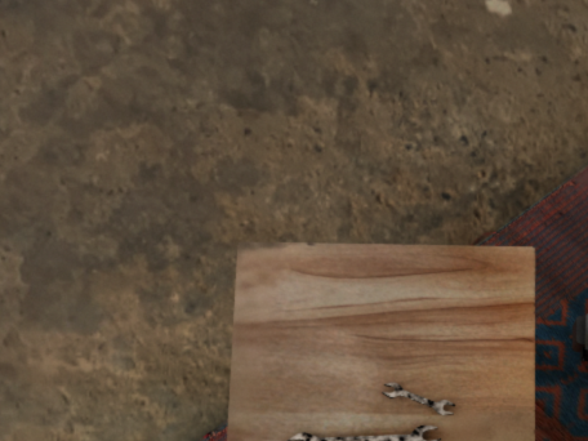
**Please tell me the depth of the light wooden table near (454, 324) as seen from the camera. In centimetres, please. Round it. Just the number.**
425

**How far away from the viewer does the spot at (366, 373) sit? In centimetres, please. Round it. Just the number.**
421

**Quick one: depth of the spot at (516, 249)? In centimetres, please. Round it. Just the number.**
430

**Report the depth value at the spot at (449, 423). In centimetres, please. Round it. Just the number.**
417

